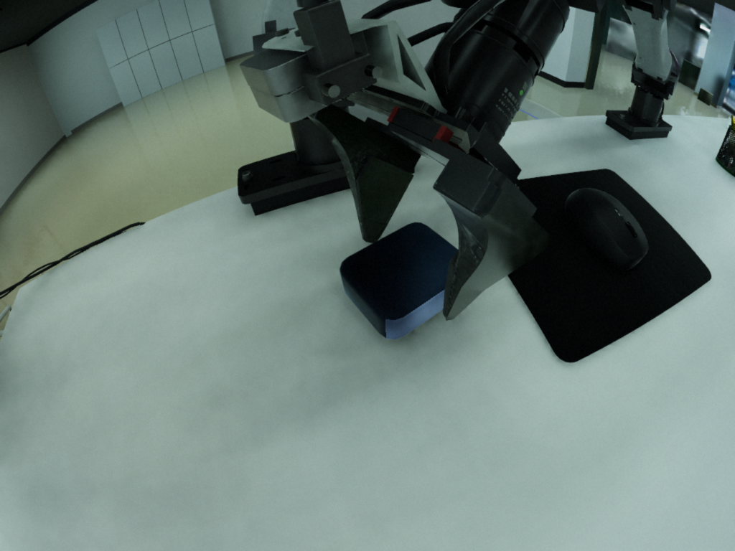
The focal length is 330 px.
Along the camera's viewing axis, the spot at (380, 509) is 14.8 cm out.
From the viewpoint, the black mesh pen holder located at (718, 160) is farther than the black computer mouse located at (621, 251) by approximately 16.0 cm.
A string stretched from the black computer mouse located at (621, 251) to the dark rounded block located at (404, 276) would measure 19.6 cm.
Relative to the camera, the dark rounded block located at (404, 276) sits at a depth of 21.3 cm.
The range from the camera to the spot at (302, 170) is 32.0 cm.
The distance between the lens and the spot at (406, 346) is 21.5 cm.
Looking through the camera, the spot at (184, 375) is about 20.9 cm away.
